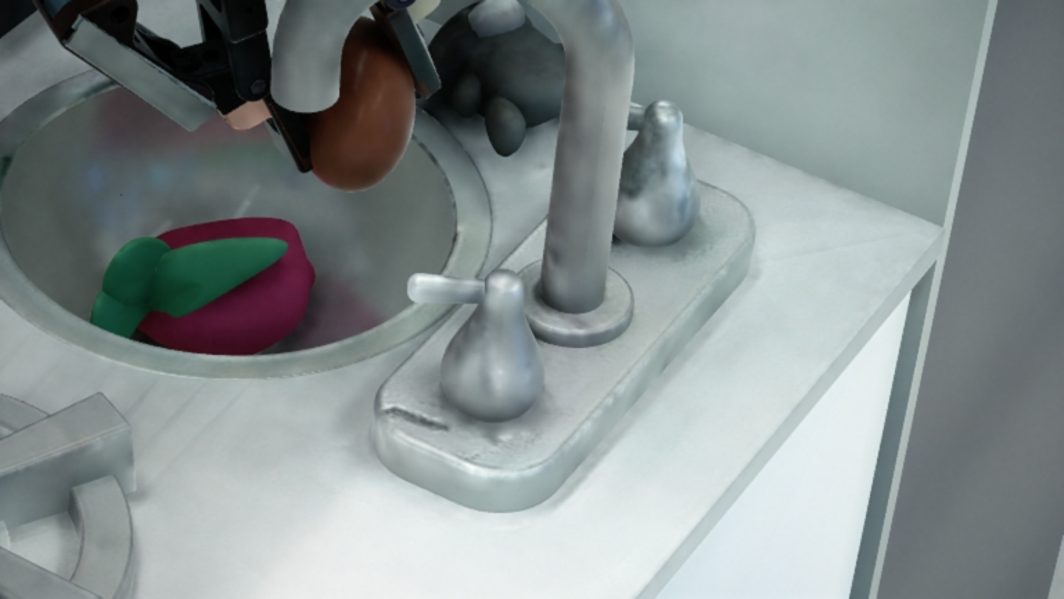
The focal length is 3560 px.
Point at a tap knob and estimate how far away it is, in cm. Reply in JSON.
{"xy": [484, 387], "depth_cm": 100.0}
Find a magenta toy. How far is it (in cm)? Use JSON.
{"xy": [148, 284], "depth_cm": 109.8}
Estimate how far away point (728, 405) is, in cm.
104.9
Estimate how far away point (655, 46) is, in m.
1.151
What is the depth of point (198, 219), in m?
1.169
